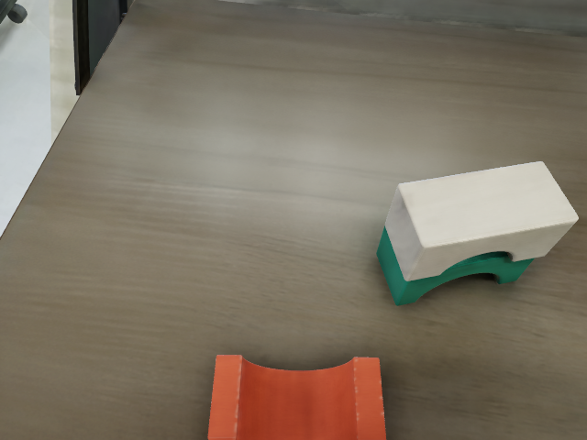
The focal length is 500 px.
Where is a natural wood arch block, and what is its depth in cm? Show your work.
Position in the image: (487, 212)
Opposite edges: (388, 235), (568, 202)
Size in pixels = sqrt((568 - 388)^2 + (235 - 202)^2) = 183 px
Real size ≈ 6.8 cm
Depth = focal length * real size / size in pixels = 500 * 6.8 / 183 = 18.6 cm
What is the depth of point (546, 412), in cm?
20.1
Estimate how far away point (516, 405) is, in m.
0.202
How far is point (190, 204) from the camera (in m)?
0.257
